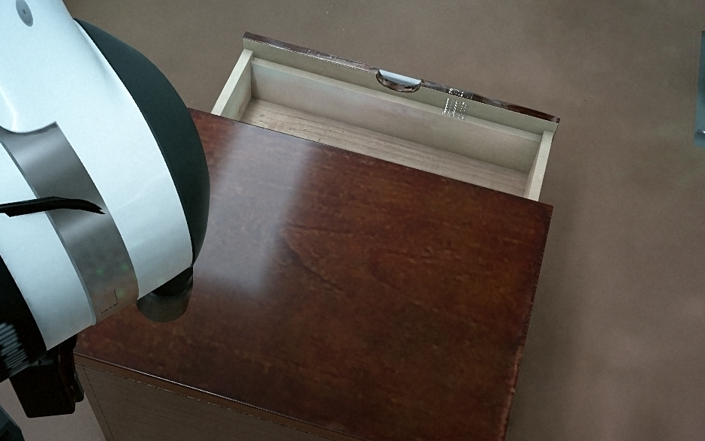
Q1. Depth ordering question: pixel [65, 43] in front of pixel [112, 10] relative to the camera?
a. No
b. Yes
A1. b

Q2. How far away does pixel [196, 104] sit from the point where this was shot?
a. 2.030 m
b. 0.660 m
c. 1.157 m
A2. c

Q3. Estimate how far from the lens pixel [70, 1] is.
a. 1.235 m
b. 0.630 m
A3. a

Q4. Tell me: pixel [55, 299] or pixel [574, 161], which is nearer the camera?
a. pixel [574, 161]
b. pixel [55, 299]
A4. b

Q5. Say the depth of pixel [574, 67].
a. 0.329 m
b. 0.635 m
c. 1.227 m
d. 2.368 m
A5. c

